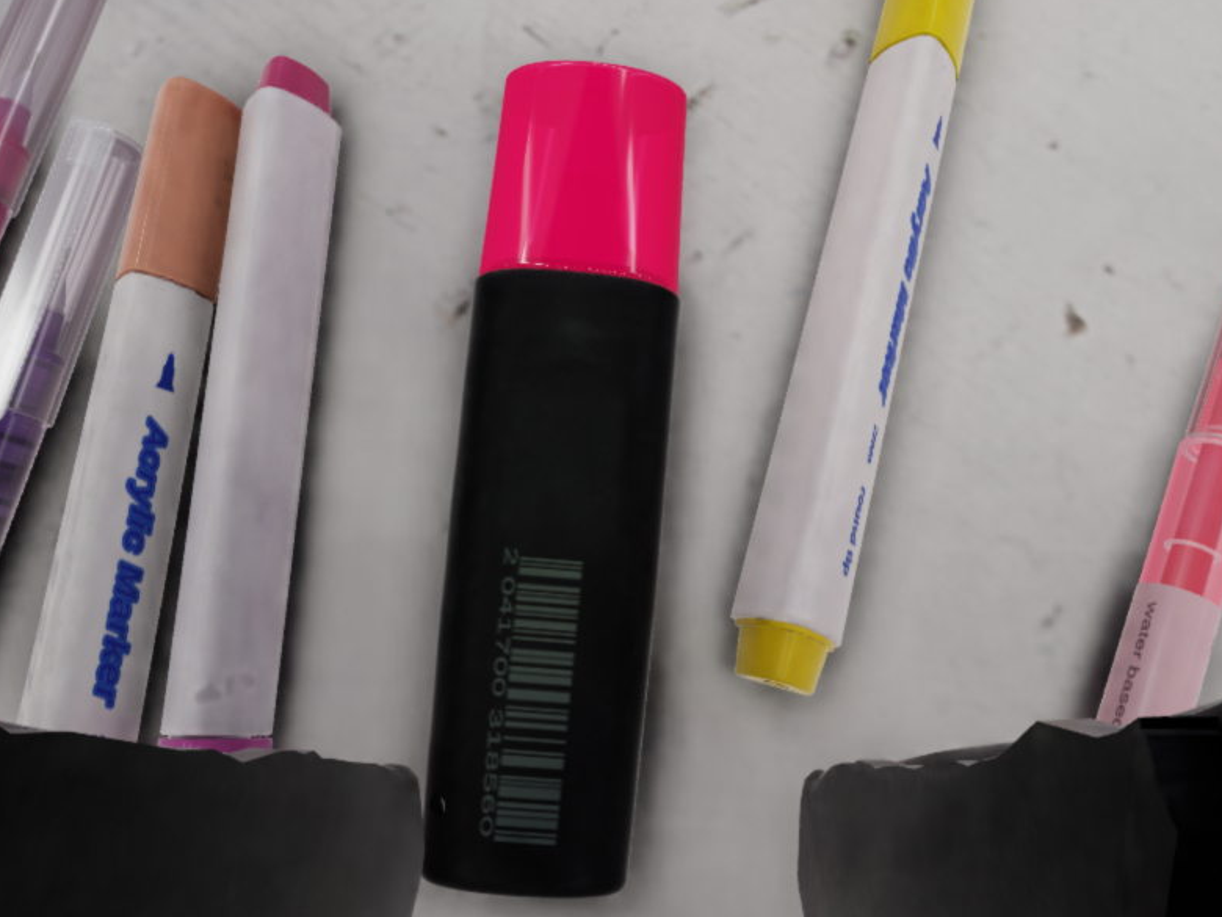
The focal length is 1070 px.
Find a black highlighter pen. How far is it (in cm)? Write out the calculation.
Location: (542, 386)
Opposite edges: (520, 896), (579, 271)
Apparent span = sqrt((579 - 520)^2 + (896 - 271)^2) = 628 px
Real span ≈ 7.3 cm
Distance = focal length * real span / apparent span = 1070 * 7.3 / 628 = 12.4 cm
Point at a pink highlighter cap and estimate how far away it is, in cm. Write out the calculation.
Location: (621, 212)
Opposite edges: (495, 164), (682, 183)
Apparent span = sqrt((682 - 495)^2 + (183 - 164)^2) = 188 px
Real span ≈ 2.6 cm
Distance = focal length * real span / apparent span = 1070 * 2.6 / 188 = 14.8 cm
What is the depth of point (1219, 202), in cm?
16.0
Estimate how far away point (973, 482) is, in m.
0.147
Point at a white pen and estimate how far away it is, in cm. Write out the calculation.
Location: (276, 174)
Opposite edges: (215, 738), (304, 66)
Apparent span = sqrt((304 - 215)^2 + (738 - 66)^2) = 678 px
Real span ≈ 9.2 cm
Distance = focal length * real span / apparent span = 1070 * 9.2 / 678 = 14.5 cm
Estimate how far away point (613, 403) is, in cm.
13.4
